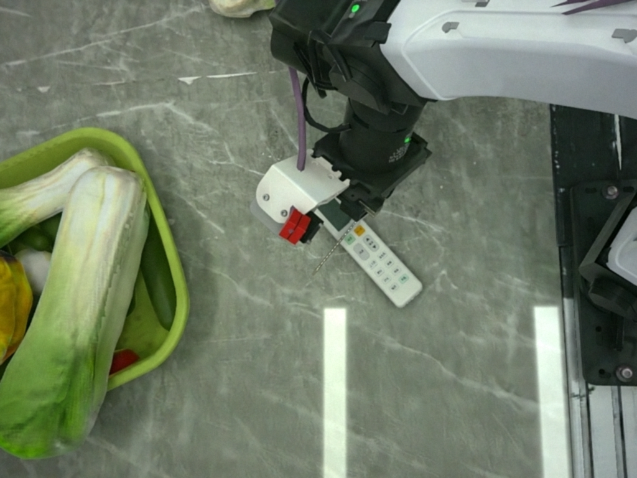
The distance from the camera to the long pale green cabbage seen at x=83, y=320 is 55 cm.
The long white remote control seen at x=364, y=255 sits 62 cm from the camera.
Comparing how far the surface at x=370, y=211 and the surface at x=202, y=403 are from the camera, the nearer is the surface at x=370, y=211.
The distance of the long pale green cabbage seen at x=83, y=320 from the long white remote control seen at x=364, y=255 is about 29 cm.
